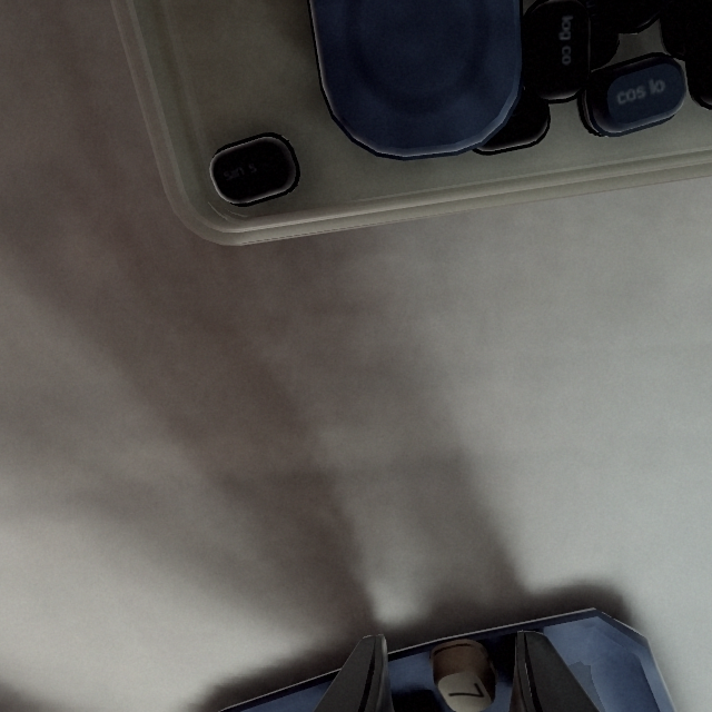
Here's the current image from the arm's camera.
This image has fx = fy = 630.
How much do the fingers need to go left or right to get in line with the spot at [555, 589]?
Right by 1.6 cm
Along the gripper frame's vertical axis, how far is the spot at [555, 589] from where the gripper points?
Up by 1.0 cm
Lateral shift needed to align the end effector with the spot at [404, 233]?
Left by 0.5 cm
